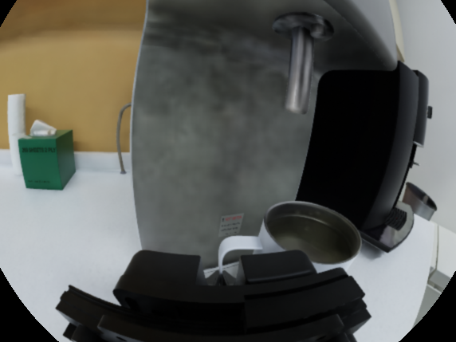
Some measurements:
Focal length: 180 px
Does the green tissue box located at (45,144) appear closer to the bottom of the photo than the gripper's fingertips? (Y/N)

N

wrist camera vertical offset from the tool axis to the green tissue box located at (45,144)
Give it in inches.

3.7in up

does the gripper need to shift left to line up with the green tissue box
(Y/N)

Y

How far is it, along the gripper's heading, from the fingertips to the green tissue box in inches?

5.3in

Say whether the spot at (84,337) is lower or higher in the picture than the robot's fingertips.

lower

